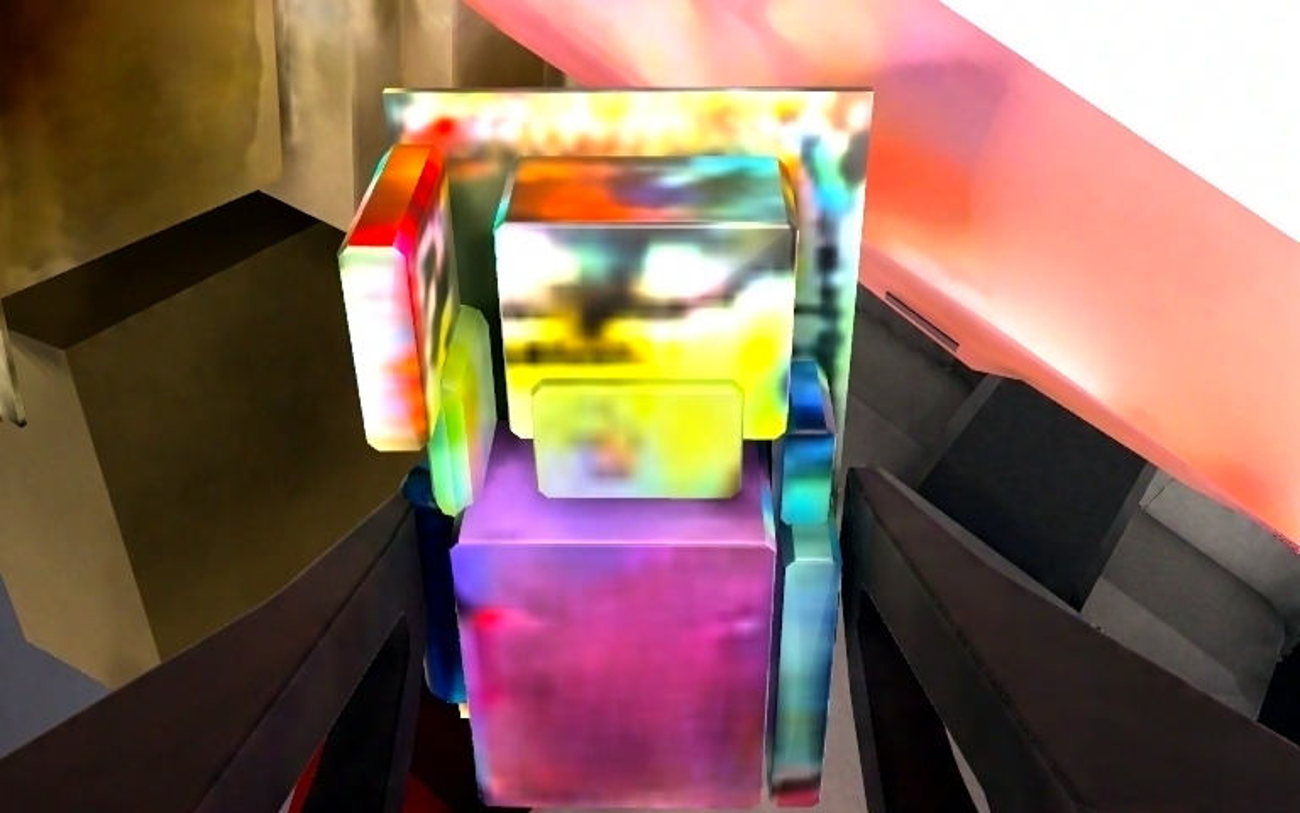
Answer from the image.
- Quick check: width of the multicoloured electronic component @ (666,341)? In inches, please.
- About 1.9 in, judging by the image.
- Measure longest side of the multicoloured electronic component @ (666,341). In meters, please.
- Roughly 0.083 m at its longest.
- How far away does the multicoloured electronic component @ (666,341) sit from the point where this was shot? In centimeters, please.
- It's 13.0 cm away.
